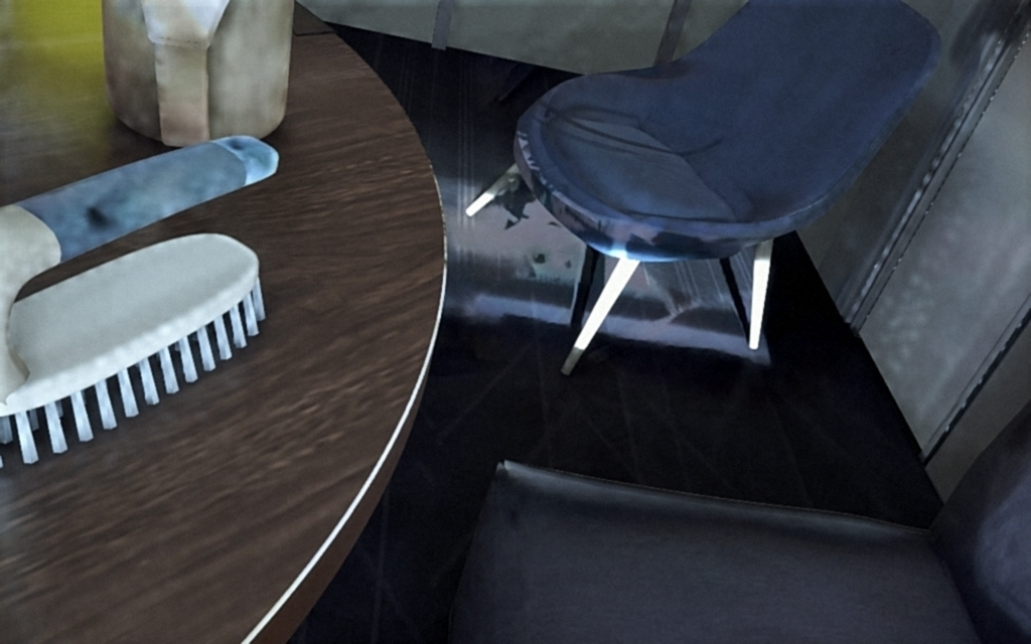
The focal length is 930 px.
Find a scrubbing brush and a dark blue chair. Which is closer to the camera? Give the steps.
Scrubbing brush: at (105, 330), depth ≈ 27.4 cm
Dark blue chair: at (791, 145), depth ≈ 210.6 cm
Compare the depths: 27.4 < 210.6
Closer: scrubbing brush
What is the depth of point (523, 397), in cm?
191.3
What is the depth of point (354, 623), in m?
1.413
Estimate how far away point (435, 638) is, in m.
1.424
